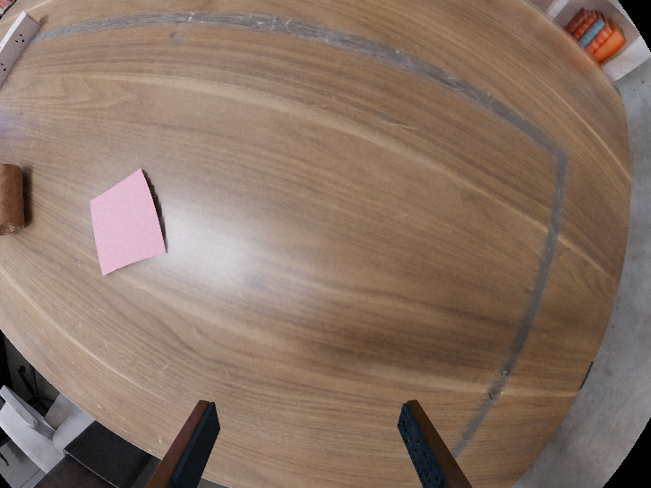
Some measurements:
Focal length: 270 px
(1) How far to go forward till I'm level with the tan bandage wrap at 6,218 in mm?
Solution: 53 mm
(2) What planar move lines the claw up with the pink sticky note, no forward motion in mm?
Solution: left 160 mm; up 113 mm
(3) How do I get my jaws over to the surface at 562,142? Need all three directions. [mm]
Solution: right 287 mm; up 193 mm; forward 90 mm
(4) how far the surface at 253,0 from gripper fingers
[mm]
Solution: 338 mm
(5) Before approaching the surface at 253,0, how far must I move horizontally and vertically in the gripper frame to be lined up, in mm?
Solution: left 53 mm; up 320 mm
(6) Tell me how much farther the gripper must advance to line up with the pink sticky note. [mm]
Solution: 84 mm
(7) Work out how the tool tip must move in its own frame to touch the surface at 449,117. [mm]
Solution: right 120 mm; up 189 mm; forward 91 mm
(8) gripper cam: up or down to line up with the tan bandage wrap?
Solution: up
